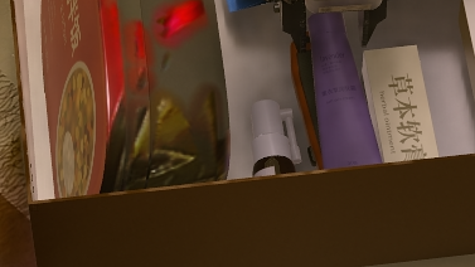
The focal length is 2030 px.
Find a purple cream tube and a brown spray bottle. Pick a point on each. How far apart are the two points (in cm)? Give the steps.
Purple cream tube: pixel (335, 107), depth ≈ 121.0 cm
Brown spray bottle: pixel (267, 165), depth ≈ 119.5 cm
Offset in the image plane ≈ 5.2 cm
Depth offset = 121.0 − 119.5 = 1.5 cm
Total distance = √(offset in the image plane² + depth offset²) = √(5.2² + 1.5²) = 5.4 cm
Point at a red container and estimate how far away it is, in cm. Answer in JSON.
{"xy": [169, 131], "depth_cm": 113.3}
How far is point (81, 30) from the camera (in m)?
1.175
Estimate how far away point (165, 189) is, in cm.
108.4
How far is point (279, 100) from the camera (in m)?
1.249
